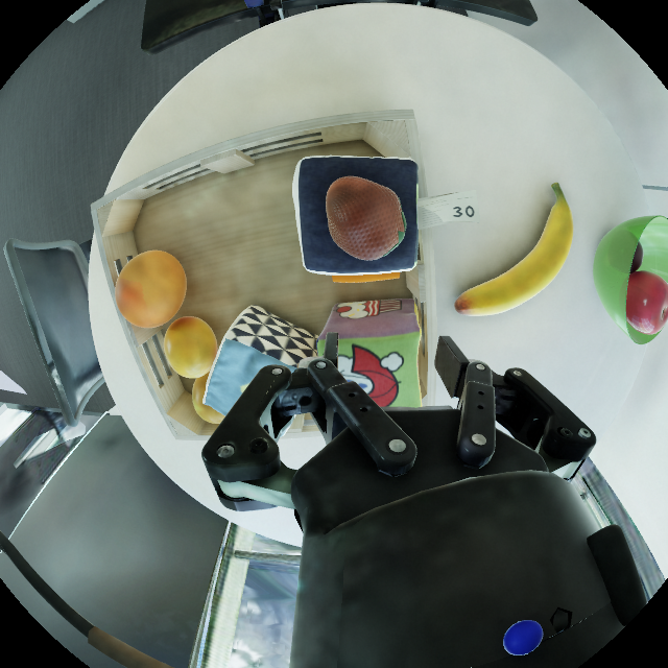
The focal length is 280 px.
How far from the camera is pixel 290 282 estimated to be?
10.48 inches

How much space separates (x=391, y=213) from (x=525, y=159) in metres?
0.220

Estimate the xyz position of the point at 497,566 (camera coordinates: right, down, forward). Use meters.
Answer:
(0.022, 0.032, 0.025)

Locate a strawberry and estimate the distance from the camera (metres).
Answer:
[367, 222], 0.132 metres

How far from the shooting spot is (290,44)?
0.563 feet

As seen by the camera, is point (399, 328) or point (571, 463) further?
point (399, 328)

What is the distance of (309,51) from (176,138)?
157mm

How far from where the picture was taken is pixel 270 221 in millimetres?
243

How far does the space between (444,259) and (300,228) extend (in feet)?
0.507

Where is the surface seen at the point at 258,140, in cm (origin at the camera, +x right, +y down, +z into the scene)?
(-5.6, -14.3, 17.1)

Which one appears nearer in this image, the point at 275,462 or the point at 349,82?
the point at 275,462

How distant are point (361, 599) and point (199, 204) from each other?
0.972ft

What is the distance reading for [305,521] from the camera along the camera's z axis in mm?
61

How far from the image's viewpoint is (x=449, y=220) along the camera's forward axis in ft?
0.529

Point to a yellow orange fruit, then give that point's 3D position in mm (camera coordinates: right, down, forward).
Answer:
[194,335], at (-130, 1, 244)

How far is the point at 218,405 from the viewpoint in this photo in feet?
0.743

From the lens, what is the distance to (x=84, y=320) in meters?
0.559

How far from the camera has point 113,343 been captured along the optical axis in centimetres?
30.7

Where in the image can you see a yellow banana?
(500, 288)
